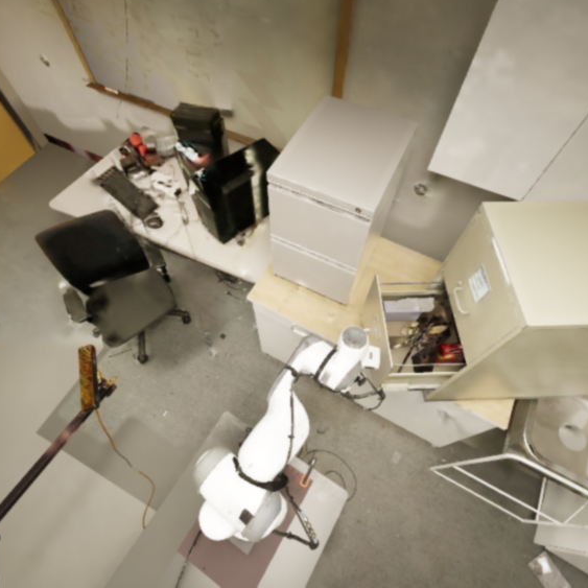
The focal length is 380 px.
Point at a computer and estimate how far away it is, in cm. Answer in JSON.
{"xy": [232, 186], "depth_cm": 186.6}
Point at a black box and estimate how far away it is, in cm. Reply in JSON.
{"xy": [186, 120], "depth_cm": 196.0}
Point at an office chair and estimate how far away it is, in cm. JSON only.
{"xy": [137, 301], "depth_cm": 225.2}
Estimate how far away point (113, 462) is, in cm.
224.1
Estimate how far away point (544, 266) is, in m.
0.955
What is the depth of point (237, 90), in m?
2.054
